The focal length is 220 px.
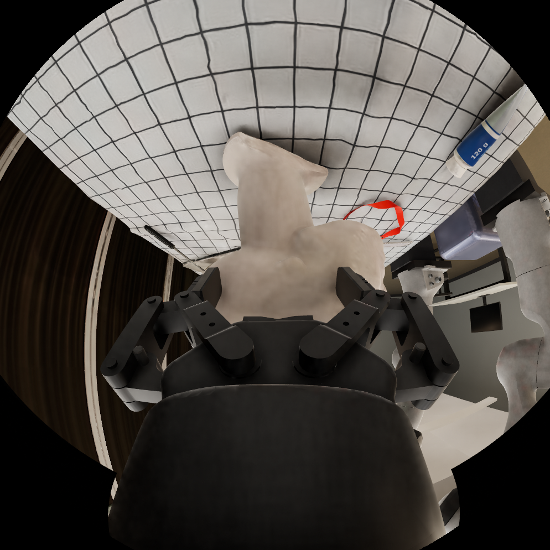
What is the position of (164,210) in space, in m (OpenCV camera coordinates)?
(-0.210, -0.121, 0.358)

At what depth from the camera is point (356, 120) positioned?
18.3 cm

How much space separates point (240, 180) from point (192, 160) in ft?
0.298

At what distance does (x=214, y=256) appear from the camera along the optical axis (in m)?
0.581

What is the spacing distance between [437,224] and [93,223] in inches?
40.52

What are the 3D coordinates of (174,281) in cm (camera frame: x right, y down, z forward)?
(-53.1, 3.5, 105.4)

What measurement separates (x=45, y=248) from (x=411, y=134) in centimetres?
86.4

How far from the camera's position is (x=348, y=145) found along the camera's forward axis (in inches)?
8.65

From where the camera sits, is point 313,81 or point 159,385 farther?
point 313,81

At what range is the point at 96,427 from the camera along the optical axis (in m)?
0.422

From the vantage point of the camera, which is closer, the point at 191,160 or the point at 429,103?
the point at 429,103

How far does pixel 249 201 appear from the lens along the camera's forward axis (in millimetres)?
203

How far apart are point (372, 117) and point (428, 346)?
227 millimetres

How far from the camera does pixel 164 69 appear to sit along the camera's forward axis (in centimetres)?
11.5

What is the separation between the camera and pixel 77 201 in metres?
0.469

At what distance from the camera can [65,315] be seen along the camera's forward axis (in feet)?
1.406

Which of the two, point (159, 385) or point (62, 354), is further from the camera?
point (62, 354)
